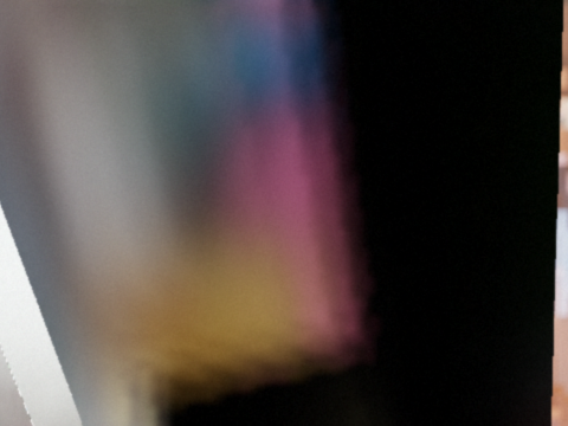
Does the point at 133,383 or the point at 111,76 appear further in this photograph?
the point at 133,383

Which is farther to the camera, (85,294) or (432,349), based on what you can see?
(432,349)

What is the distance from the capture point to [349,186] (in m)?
0.634

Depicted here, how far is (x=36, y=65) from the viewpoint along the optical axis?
552mm

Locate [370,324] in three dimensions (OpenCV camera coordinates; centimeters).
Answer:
(5.8, 7.4, 70.2)

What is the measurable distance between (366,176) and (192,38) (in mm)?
140

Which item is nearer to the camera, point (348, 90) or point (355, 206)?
point (348, 90)

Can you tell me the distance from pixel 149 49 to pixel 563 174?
0.810ft

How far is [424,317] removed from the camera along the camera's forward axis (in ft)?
2.322

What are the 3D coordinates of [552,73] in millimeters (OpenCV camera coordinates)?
(156, -81, 614)

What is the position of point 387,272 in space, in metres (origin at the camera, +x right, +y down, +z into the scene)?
(0.066, 0.038, 0.679)

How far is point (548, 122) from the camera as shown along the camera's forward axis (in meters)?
0.633

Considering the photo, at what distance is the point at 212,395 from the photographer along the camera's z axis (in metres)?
0.713

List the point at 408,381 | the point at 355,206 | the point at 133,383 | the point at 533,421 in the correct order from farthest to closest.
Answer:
the point at 533,421, the point at 408,381, the point at 133,383, the point at 355,206

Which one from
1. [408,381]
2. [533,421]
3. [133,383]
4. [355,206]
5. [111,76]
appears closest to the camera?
[111,76]

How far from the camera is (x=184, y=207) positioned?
621 mm

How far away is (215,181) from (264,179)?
2.8 cm

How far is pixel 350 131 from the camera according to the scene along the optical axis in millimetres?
611

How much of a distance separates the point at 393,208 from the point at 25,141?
8.73 inches

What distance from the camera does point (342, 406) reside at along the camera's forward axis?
74.3 centimetres

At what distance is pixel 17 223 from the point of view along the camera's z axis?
0.606m

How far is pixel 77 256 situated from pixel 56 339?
0.214ft

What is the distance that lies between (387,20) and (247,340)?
0.766 feet
